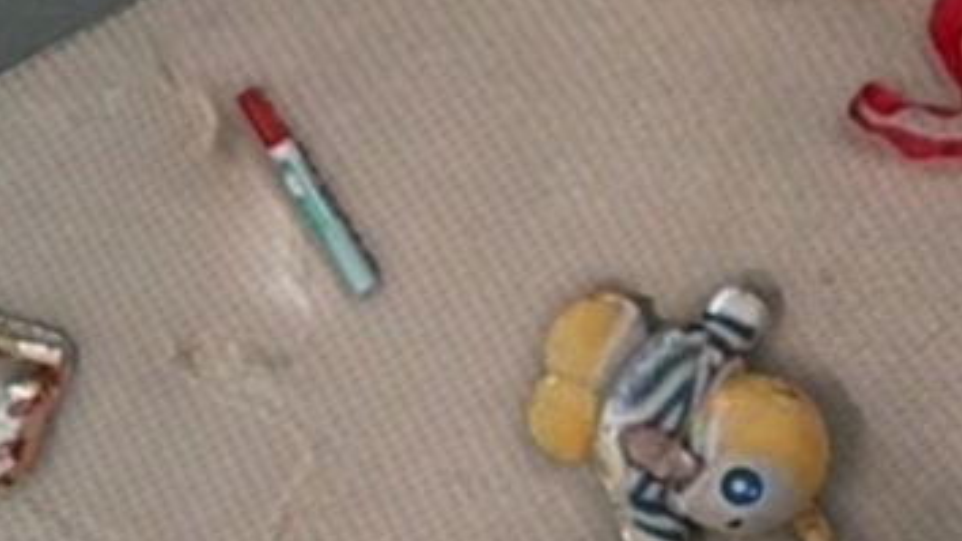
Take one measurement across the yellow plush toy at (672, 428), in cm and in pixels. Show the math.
Physical span ≈ 18.9 cm
Opposite edges: (533, 434), (823, 422)
Span in the image = √((823 - 533)² + (434 - 422)²) = 290 px
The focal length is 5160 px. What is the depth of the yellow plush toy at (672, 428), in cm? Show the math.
Depth = focal length · physical span / span in the image = 5160 · 18.9 / 290 = 336.3 cm
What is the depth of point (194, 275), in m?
3.35
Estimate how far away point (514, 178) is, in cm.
335.4
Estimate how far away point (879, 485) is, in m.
3.33
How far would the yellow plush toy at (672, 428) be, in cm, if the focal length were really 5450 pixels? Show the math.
Depth = focal length · physical span / span in the image = 5450 · 18.9 / 290 = 355.2 cm
